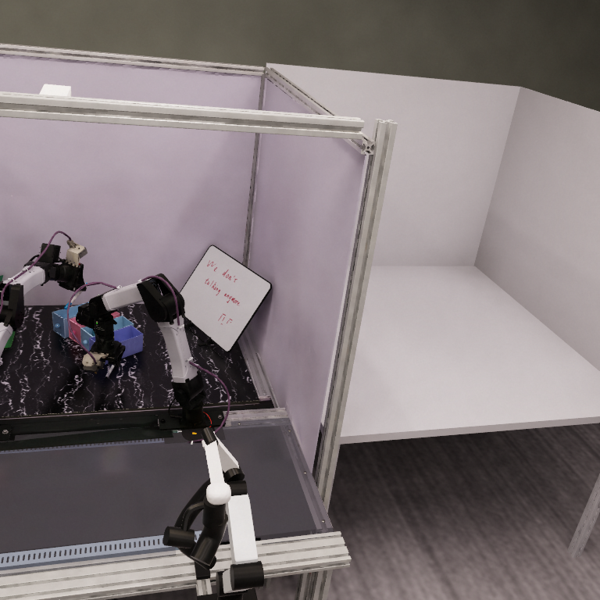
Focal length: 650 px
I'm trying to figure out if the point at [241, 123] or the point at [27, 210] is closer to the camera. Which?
The point at [241, 123].

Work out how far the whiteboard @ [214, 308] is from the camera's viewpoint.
Approximately 2.45 metres.

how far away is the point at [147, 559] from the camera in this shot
Approximately 1.52 metres.

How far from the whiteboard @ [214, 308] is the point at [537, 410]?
Approximately 1.23 metres.

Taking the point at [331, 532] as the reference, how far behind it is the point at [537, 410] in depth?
Approximately 0.64 metres.

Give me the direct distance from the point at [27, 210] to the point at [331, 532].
Approximately 1.57 metres.

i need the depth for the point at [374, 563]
Approximately 2.54 metres.

